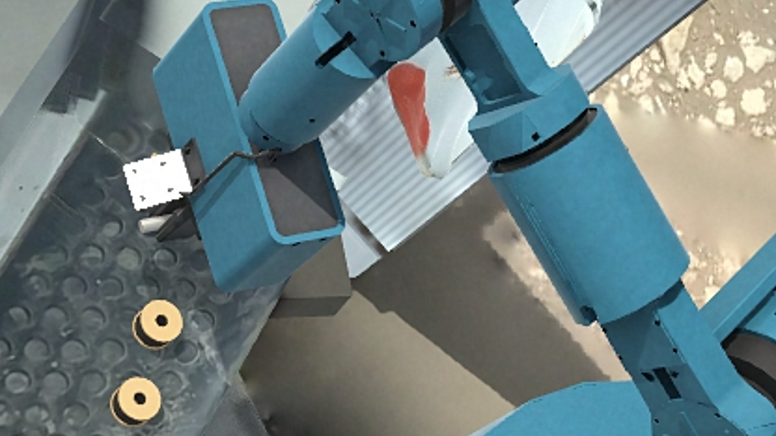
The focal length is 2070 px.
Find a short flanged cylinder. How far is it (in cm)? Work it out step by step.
Pixel: (166, 323)
Edge pixels: (139, 342), (175, 307)
Apparent size = √((175 - 139)² + (342 - 307)²) = 50 px
True size ≈ 3.0 cm
Depth = focal length · true size / apparent size = 2070 · 3.0 / 50 = 124.2 cm
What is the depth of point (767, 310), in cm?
110.7
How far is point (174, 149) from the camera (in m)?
1.198
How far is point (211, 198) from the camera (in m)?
1.156
